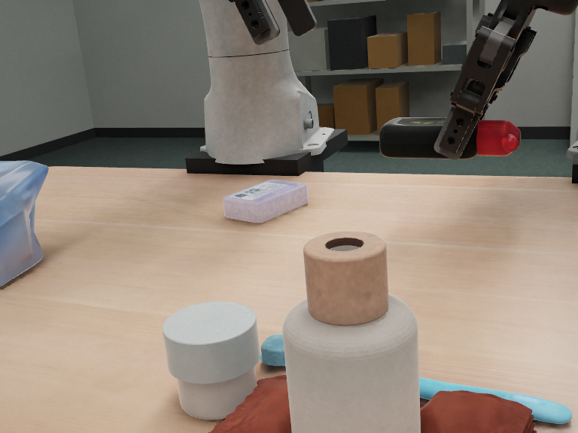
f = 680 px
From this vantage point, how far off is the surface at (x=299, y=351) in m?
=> 0.298
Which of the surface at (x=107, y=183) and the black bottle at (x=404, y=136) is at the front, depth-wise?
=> black bottle at (x=404, y=136)
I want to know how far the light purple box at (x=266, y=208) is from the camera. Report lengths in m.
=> 0.712
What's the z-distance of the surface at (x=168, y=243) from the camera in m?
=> 0.676
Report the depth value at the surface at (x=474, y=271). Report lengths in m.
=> 0.548
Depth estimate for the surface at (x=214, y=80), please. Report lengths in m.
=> 0.912
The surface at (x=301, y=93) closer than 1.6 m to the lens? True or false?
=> True.
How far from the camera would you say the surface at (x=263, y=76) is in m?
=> 0.886
